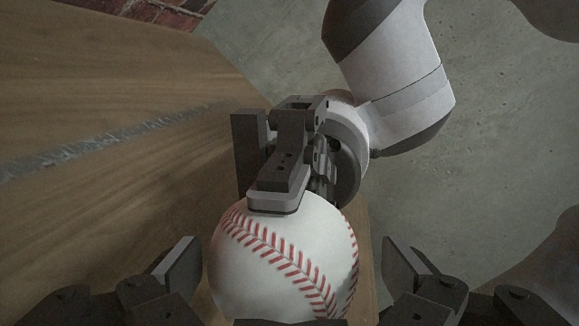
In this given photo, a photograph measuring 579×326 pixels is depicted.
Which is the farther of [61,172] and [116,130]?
[116,130]

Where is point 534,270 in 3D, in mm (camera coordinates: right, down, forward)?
(362, 158, 448)

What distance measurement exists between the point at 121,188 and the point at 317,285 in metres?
0.27

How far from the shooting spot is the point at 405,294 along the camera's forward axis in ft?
0.27

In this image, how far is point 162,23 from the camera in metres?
0.73

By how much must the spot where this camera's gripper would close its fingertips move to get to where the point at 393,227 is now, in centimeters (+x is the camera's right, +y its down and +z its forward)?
(34.2, 17.2, 85.5)

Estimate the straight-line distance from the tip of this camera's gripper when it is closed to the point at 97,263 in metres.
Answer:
0.19

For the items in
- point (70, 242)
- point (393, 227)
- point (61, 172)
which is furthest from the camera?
point (393, 227)

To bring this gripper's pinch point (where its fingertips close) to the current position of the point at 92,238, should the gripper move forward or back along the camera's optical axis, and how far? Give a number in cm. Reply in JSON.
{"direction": "forward", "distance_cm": 10.8}

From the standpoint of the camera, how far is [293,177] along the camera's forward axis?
0.13 metres

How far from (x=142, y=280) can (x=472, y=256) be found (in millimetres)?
1120

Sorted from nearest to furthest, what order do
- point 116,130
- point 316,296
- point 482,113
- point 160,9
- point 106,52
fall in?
point 316,296 < point 116,130 < point 106,52 < point 160,9 < point 482,113

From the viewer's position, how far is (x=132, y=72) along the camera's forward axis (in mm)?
486

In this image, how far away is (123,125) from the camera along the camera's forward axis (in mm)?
384

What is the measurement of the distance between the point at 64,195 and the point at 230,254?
0.735ft

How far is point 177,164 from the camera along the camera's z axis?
0.41 metres

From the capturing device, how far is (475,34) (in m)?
0.80

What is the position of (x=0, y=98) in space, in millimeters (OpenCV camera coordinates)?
(-272, -61, 285)

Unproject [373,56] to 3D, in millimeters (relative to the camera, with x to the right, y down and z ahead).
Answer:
(81, -103, 293)

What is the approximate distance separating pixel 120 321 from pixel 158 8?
29.25 inches

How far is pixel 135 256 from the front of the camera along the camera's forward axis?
0.27 m

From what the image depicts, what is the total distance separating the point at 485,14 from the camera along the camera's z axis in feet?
2.57

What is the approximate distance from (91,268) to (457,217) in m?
0.99

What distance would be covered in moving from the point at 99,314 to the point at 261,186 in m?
0.07

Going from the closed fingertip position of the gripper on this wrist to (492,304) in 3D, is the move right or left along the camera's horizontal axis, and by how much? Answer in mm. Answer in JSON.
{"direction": "right", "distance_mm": 62}

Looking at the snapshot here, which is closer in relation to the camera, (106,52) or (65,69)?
(65,69)

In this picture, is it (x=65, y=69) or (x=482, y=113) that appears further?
(x=482, y=113)
